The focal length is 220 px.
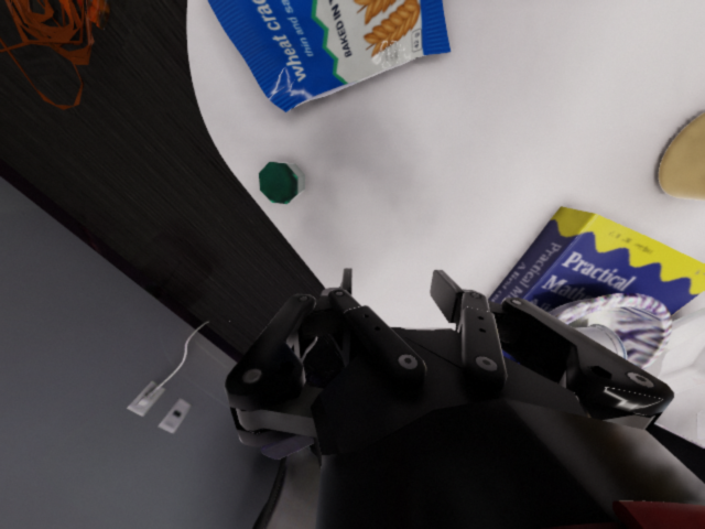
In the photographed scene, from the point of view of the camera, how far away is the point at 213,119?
0.725 ft

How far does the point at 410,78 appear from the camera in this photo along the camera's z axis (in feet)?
0.679

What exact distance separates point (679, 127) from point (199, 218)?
1.305 metres

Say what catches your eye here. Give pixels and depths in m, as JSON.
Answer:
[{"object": "green block", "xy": [279, 179], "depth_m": 0.207}]

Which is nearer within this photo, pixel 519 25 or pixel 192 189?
pixel 519 25

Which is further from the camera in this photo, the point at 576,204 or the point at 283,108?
the point at 576,204

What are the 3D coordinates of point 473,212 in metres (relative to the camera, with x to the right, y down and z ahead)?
(0.144, -0.063, 0.259)

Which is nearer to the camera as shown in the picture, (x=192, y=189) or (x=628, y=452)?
(x=628, y=452)

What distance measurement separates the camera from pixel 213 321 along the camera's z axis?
49.36 inches

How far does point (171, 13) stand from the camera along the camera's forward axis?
0.720 metres

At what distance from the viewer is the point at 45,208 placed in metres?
0.937

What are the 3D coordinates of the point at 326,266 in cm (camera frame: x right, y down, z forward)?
(-3.5, 0.2, 29.0)

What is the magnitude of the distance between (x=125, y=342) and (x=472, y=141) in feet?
4.533

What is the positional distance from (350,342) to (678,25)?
0.389m

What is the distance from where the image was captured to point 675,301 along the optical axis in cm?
25.6

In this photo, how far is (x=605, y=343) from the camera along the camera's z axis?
0.234m

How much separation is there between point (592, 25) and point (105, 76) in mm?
1346

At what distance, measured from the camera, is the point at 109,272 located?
3.320 feet
